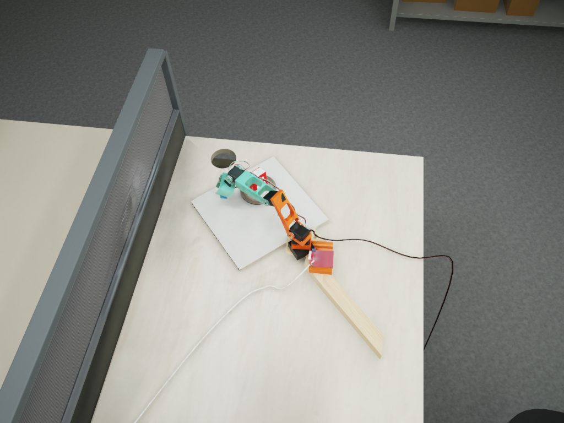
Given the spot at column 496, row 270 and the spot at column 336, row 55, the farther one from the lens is the spot at column 336, row 55.
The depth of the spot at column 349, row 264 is 1.46 meters.
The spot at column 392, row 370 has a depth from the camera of 1.29 meters.
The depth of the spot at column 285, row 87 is 2.91 meters.
